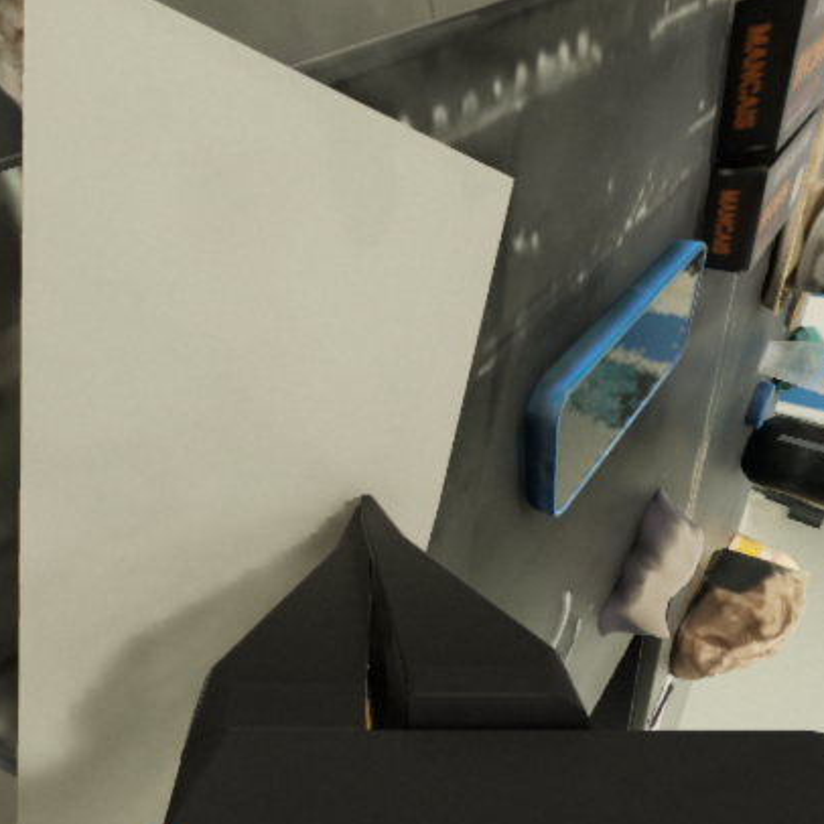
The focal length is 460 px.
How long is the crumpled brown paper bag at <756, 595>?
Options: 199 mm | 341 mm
199 mm
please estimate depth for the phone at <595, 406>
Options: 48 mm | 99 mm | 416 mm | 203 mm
203 mm
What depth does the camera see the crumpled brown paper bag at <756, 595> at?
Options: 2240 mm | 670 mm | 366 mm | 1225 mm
670 mm
